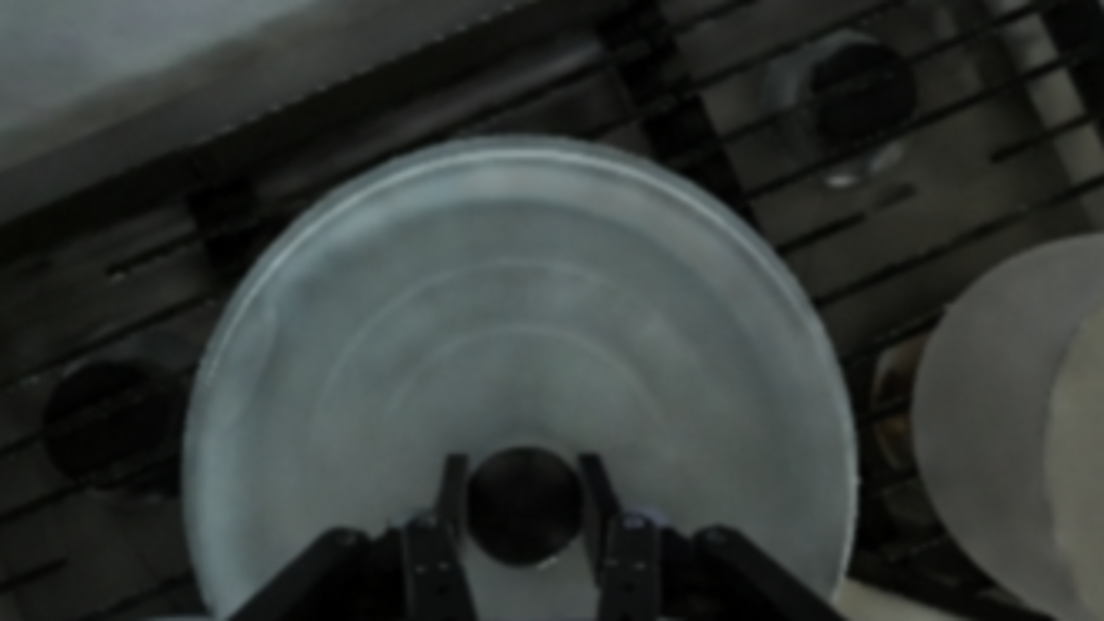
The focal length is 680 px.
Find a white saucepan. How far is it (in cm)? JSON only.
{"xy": [998, 445], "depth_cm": 28.7}
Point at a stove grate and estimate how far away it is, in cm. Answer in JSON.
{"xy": [431, 71], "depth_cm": 38.9}
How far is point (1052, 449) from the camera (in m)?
0.259
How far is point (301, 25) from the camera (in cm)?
41.6
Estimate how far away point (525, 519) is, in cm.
19.7
